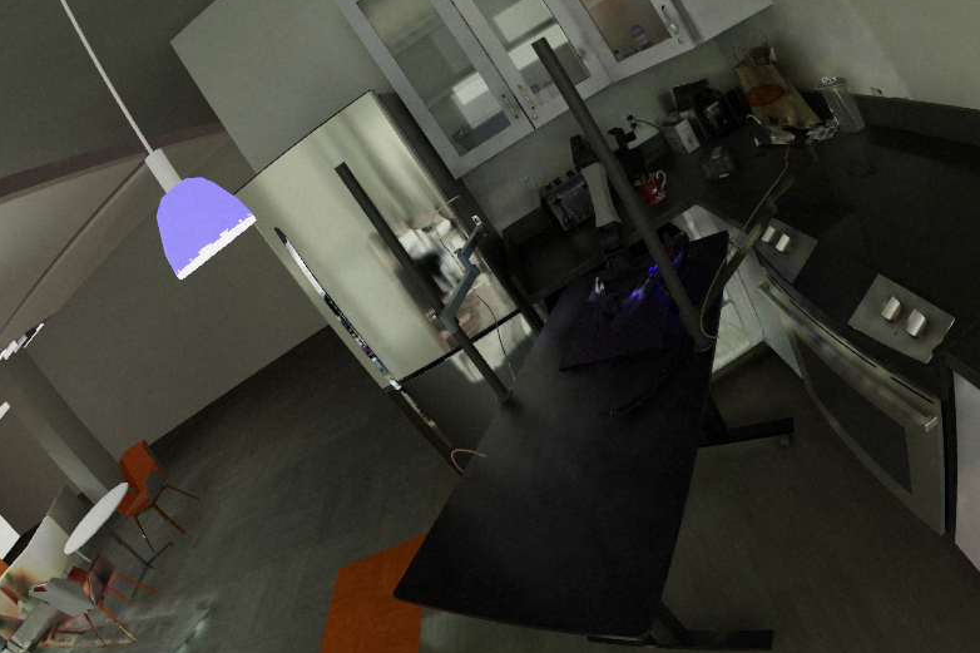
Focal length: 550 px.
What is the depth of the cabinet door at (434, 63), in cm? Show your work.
Actual size ≈ 36.4 cm
Opposite edges: (395, 90), (474, 36)
Size in the image = √((474 - 395)² + (90 - 36)²) = 96 px
Depth = focal length · actual size / size in the image = 550 · 36.4 / 96 = 208.5 cm
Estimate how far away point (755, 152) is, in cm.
186.7
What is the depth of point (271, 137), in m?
2.362
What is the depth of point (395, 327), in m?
1.870
